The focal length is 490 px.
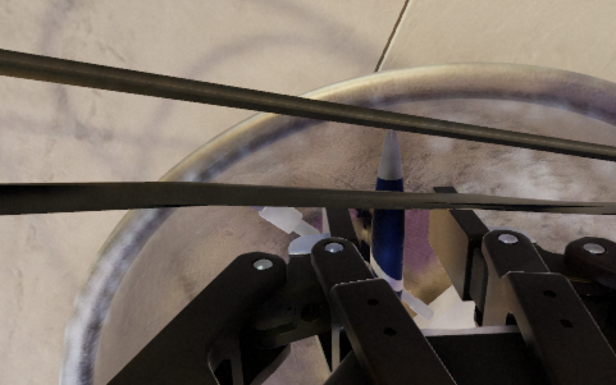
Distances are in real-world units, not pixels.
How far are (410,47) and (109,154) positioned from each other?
0.116 metres

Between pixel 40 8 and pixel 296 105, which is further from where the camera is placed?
pixel 40 8

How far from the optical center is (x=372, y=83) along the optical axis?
0.321 feet

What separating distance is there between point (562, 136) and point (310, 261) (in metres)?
0.080

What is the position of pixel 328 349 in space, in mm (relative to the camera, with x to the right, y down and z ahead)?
(5, 39, 123)

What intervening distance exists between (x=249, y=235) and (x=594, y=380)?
0.415 ft

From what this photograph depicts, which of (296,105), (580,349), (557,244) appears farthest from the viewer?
(557,244)

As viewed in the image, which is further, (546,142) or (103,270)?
(103,270)

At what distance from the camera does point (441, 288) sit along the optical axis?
0.679ft

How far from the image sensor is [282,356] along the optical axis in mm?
123

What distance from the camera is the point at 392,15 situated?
0.543 ft

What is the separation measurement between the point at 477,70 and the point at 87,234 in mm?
161

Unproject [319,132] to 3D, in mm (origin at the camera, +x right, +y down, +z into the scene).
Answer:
(3, -18, 151)

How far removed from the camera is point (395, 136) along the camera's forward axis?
154 millimetres

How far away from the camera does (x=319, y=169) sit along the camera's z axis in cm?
17.5

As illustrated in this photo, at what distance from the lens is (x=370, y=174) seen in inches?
7.20

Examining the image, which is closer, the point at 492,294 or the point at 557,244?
the point at 492,294

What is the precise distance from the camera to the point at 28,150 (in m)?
0.181

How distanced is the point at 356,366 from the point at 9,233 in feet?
0.542

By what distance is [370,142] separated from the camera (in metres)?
0.167

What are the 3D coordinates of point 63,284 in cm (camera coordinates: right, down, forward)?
(-10.2, 3.8, 20.4)

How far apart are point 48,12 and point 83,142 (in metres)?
0.046

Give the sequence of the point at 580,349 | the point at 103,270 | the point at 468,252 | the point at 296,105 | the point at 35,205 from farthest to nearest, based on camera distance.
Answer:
the point at 468,252
the point at 103,270
the point at 580,349
the point at 296,105
the point at 35,205
